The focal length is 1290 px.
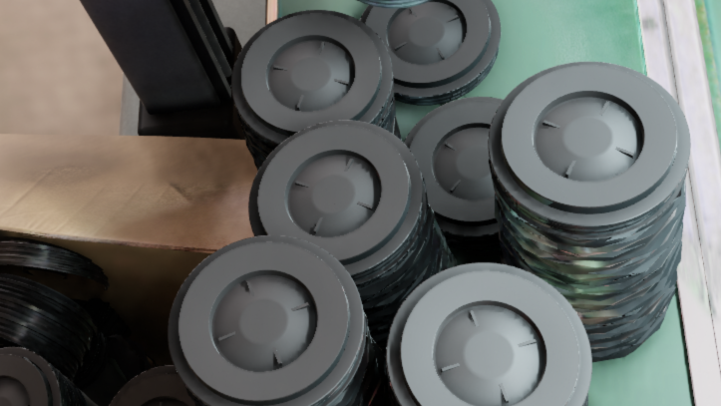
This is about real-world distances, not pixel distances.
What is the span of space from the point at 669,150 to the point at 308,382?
0.271 metres

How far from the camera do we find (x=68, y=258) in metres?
1.182

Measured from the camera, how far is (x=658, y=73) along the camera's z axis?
109.4 cm

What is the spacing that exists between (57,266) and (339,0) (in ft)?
1.180

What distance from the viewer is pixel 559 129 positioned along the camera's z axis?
85.1 cm

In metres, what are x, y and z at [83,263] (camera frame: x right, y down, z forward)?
(-0.260, 0.057, 1.192)

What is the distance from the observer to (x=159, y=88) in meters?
1.616

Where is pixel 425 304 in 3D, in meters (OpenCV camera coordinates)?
(0.041, 0.064, 0.821)

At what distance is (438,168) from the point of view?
1053mm

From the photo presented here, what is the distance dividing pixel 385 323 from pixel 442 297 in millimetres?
146

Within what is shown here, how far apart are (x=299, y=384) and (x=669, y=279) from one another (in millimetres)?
301

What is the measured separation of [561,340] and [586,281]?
82mm

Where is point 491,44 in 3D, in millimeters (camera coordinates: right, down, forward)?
(112, -137, 1117)

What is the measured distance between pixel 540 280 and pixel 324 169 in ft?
0.612

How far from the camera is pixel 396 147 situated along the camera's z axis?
0.931 meters

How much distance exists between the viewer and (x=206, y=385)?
2.638ft

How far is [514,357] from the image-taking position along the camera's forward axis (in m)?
0.810

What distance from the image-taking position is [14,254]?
117.6 cm
